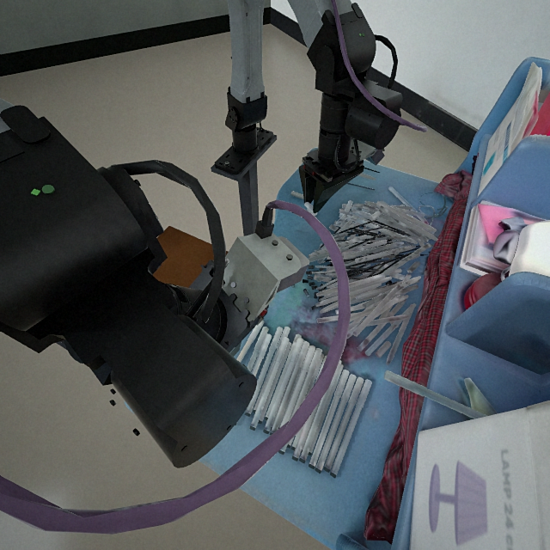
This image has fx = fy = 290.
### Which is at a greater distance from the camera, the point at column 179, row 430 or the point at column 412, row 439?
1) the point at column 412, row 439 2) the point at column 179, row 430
1

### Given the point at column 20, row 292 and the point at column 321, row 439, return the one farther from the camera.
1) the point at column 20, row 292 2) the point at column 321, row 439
2

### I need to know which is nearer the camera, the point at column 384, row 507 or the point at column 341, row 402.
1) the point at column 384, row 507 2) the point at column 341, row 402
1

